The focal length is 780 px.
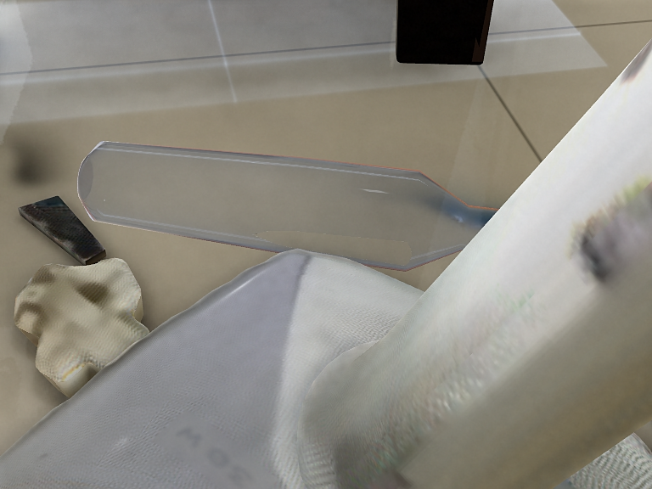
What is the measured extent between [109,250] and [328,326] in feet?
0.53

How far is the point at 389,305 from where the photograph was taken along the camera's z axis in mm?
387

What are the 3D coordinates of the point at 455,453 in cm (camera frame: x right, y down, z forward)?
(4.0, 6.4, 23.9)

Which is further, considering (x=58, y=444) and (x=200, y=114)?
(x=200, y=114)

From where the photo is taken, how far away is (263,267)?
0.42 meters

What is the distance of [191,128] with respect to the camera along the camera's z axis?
538 mm

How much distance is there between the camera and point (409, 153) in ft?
1.74

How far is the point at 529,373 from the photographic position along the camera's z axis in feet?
0.66

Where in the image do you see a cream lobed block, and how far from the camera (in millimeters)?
(90, 315), 397 millimeters

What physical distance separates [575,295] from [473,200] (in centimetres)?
32.6

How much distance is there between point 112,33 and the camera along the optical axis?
61.6cm

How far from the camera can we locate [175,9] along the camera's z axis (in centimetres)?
64.7

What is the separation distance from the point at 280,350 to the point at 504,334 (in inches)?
6.39

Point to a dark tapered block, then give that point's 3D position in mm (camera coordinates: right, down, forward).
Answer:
(75, 241), at (-144, -2, 449)

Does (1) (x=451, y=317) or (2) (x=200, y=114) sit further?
(2) (x=200, y=114)

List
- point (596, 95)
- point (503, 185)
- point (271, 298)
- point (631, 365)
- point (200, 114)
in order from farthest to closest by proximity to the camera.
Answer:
point (596, 95) > point (200, 114) > point (503, 185) > point (271, 298) > point (631, 365)

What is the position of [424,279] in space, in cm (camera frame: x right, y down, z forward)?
(5.7, 2.0, 45.1)

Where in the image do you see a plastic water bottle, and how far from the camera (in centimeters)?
(249, 193), 42.3 centimeters

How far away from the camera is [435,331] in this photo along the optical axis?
231 mm

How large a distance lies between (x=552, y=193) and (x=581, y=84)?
0.46 metres
